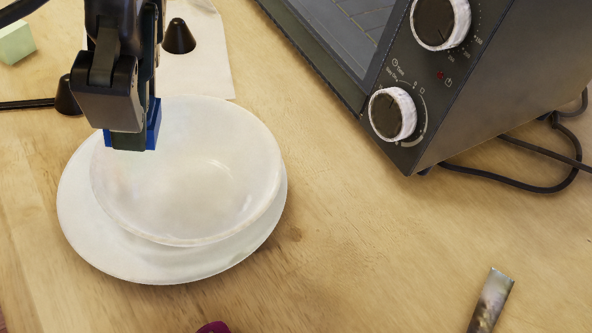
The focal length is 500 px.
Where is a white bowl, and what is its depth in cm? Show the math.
Location: (196, 198)
Edges: (111, 219), (264, 124)
Size in the image = √((264 − 111)² + (219 − 124)²) = 180 px
Physical size ≈ 13.6 cm
Distance = focal length × physical size / size in the image = 500 × 13.6 / 180 = 37.8 cm
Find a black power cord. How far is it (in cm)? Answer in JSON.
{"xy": [577, 145], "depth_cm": 48.1}
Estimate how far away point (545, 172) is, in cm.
46.5
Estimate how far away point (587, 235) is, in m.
0.422
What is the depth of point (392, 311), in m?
0.356
